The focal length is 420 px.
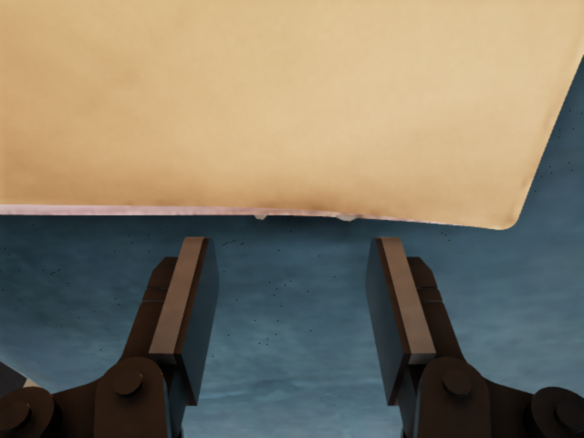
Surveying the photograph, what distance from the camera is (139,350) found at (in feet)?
0.294

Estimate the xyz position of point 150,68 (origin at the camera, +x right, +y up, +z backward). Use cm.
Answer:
(-3.0, 3.1, -8.8)

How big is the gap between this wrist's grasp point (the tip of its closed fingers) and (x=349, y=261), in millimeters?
34

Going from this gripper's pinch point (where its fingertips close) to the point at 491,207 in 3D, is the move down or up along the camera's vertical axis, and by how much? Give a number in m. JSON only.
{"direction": "up", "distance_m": 0.017}

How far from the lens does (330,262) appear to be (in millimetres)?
145

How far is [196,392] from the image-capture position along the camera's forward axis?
0.322 feet

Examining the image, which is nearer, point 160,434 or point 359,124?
point 160,434

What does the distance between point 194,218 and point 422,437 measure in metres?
0.087

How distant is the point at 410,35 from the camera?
0.081 m

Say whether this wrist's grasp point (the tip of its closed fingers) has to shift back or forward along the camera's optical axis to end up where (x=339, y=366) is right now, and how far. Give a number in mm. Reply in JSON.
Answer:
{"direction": "forward", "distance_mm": 84}

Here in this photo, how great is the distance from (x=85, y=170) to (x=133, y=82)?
0.029 metres

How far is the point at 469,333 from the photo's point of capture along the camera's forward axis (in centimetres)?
17.7

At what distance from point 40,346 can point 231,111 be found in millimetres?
161

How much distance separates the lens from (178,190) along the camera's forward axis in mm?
109

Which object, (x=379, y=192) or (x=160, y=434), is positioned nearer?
(x=160, y=434)

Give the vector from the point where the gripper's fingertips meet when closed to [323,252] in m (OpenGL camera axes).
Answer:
(0.010, 0.003, -0.025)

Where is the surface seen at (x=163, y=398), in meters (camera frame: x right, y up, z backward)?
(-0.023, -0.033, -0.077)

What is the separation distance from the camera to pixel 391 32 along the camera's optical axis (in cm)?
8.1

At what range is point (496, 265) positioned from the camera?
0.475ft

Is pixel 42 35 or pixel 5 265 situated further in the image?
pixel 5 265

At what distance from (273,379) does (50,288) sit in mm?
111

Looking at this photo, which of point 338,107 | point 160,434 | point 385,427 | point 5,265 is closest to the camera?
point 160,434

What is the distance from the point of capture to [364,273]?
0.149 metres

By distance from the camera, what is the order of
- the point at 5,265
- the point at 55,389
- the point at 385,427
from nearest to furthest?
the point at 5,265 < the point at 55,389 < the point at 385,427

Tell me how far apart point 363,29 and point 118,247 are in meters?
0.104

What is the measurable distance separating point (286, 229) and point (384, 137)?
0.049 m

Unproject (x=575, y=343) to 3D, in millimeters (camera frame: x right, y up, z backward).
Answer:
(122, -54, -182)
